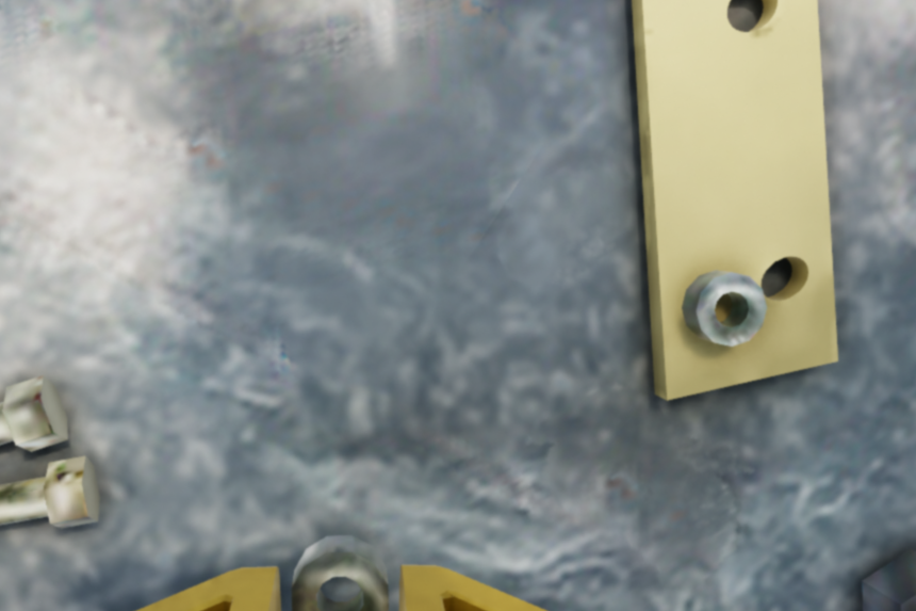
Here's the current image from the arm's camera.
What's the range from the camera to the yellow metal plate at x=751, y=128? Report lengths in millimeters. Just the number. 121
how far to strafe and how far to raise or lower to aim at the yellow metal plate
Report lengths in millimeters. Just the number. Use signs: + is right and up. (60, 39)
